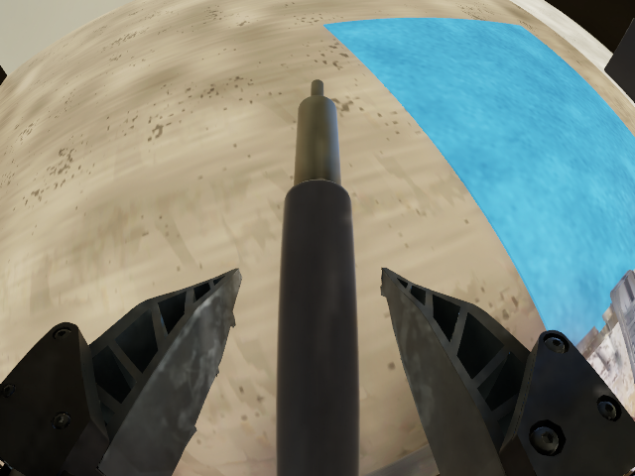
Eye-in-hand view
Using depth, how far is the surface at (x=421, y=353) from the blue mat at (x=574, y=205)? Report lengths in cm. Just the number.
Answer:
17.8
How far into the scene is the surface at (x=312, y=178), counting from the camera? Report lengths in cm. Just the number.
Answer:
12.4
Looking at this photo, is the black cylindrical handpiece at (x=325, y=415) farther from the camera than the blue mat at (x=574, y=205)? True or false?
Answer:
false
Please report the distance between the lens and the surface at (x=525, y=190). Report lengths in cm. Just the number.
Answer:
15.0
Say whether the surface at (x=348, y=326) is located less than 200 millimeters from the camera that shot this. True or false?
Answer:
true
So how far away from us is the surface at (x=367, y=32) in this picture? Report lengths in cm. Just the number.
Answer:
22.9
